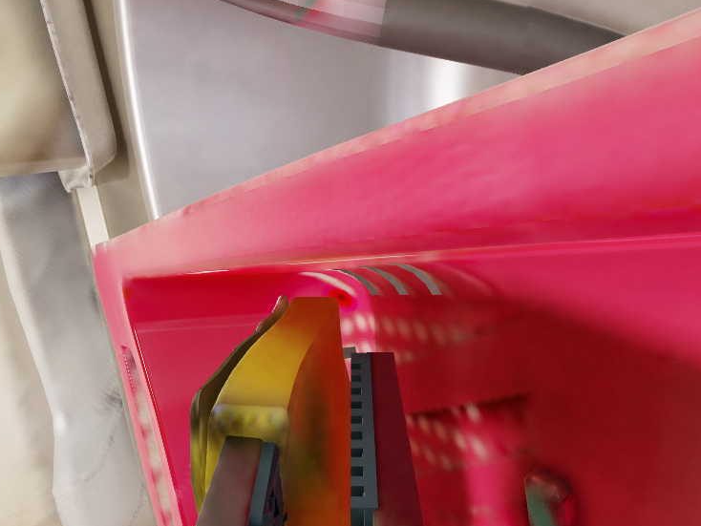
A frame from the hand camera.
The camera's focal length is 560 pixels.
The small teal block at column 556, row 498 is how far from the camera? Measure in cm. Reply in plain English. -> About 14.3 centimeters.
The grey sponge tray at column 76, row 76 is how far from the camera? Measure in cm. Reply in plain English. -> About 22.5 centimeters.
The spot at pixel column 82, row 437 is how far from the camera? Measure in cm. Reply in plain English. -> About 32.0 centimeters.
